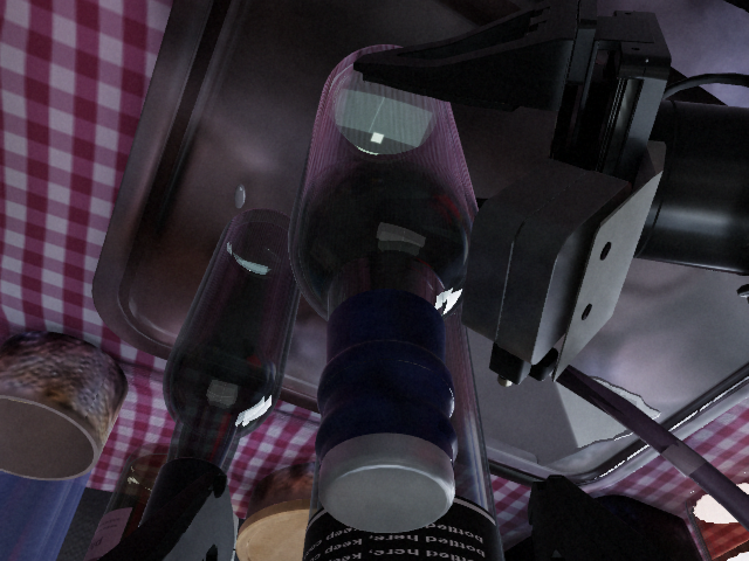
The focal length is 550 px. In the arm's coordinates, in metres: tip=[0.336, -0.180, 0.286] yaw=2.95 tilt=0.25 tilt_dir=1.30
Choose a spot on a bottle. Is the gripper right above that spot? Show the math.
Bottle: pixel (385, 214)
Going straight down, the gripper lands at: (386, 112)
Error right in the image ≈ 0.001 m
Error up in the image ≈ 0.024 m (as if seen from straight overhead; perspective puts the point's pixel below the landing spot)
Image right, in the arm's axes = (cos(yaw), sin(yaw)) = (cos(2.95), sin(2.95)) = (-0.982, 0.190)
Image up, in the arm's axes = (-sin(yaw), cos(yaw)) = (-0.190, -0.982)
Move = error right * image right + error up * image up = 0.001 * (-0.982, 0.190) + 0.024 * (-0.190, -0.982) = (-0.006, -0.023) m
New position = tip + move = (0.336, -0.180) + (-0.006, -0.023) = (0.330, -0.203) m
Length of the move = sqrt((-0.006)^2 + (-0.023)^2) = 0.024 m
Lined up (within 0.02 m)? 0.024 >= 0.02, so no
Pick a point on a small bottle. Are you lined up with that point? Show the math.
Small bottle: pixel (225, 327)
Going straight down, the gripper lands at: (386, 112)
Error right in the image ≈ -0.064 m
Error up in the image ≈ -0.055 m
Image right, in the arm's axes = (cos(yaw), sin(yaw)) = (cos(2.95), sin(2.95)) = (-0.982, 0.190)
Image up, in the arm's axes = (-sin(yaw), cos(yaw)) = (-0.190, -0.982)
Move = error right * image right + error up * image up = -0.064 * (-0.982, 0.190) + (-0.055) * (-0.190, -0.982) = (0.073, 0.042) m
New position = tip + move = (0.336, -0.180) + (0.073, 0.042) = (0.409, -0.138) m
Length of the move = sqrt(0.073^2 + 0.042^2) = 0.084 m
Lined up (within 0.02 m)? 0.084 >= 0.02, so no
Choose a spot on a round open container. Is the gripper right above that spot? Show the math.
Round open container: pixel (88, 387)
Going straight down, the gripper lands at: (386, 112)
Error right in the image ≈ -0.193 m
Error up in the image ≈ -0.183 m
Image right, in the arm's axes = (cos(yaw), sin(yaw)) = (cos(2.95), sin(2.95)) = (-0.982, 0.190)
Image up, in the arm's axes = (-sin(yaw), cos(yaw)) = (-0.190, -0.982)
Move = error right * image right + error up * image up = -0.193 * (-0.982, 0.190) + (-0.183) * (-0.190, -0.982) = (0.224, 0.143) m
New position = tip + move = (0.336, -0.180) + (0.224, 0.143) = (0.560, -0.037) m
Length of the move = sqrt(0.224^2 + 0.143^2) = 0.266 m
Lined up (within 0.02 m)? 0.266 >= 0.02, so no
